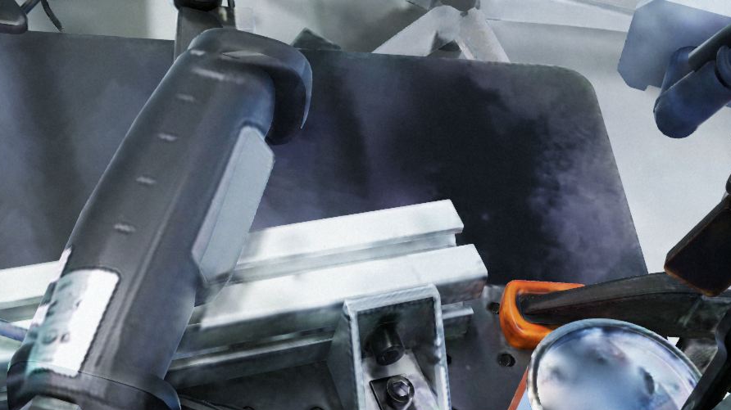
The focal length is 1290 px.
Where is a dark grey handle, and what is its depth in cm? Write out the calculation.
Pixel: (112, 347)
Edges: (72, 233), (221, 290)
Size in pixels = √((221 - 72)² + (290 - 233)²) = 160 px
Real size ≈ 5.1 cm
Distance = focal length · real size / size in pixels = 1290 · 5.1 / 160 = 41.1 cm
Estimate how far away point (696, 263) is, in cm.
43.7
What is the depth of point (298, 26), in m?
1.764
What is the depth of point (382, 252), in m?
0.489
